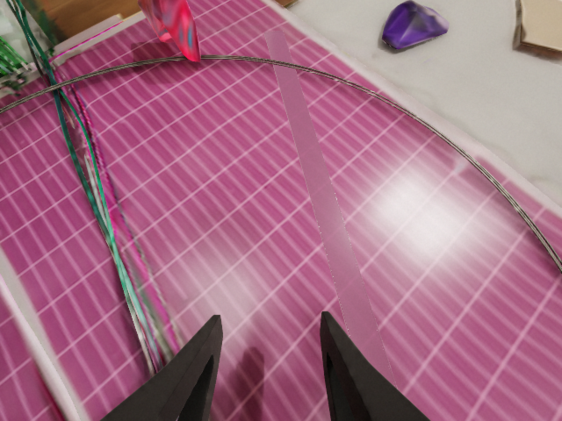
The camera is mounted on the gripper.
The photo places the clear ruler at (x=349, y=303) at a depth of 14.7 centimeters.
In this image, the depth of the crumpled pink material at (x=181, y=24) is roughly 18.1 centimeters.
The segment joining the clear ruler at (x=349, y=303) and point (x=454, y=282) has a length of 7.4 centimeters.
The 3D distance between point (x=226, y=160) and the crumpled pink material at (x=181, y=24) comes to 10.8 centimeters.
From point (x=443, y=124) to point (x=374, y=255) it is 13.6 centimeters.
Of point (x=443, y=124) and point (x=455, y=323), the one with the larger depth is point (x=443, y=124).
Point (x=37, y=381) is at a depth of 13.9 centimeters.
